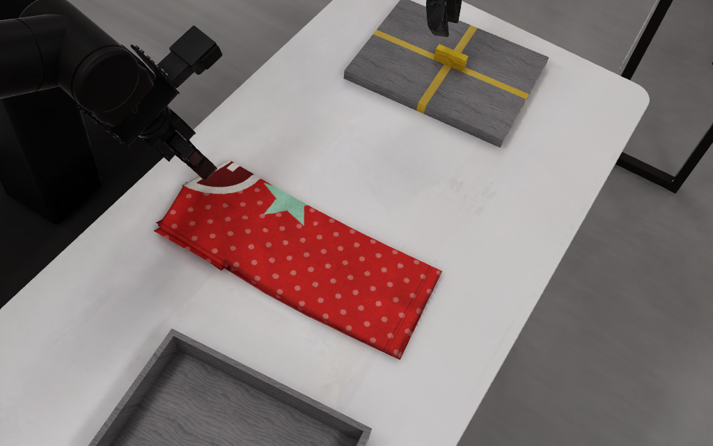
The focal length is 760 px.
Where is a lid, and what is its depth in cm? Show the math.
Pixel: (466, 86)
Opposite edges: (371, 35), (524, 102)
Apparent span = √((524 - 371)² + (102 - 35)²) = 167 px
Physical span ≈ 29.7 cm
Distance from the camera = focal length × physical span / apparent span = 760 × 29.7 / 167 = 135.2 cm
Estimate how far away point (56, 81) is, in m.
0.78
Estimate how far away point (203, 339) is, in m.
1.01
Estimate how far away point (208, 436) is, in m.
0.93
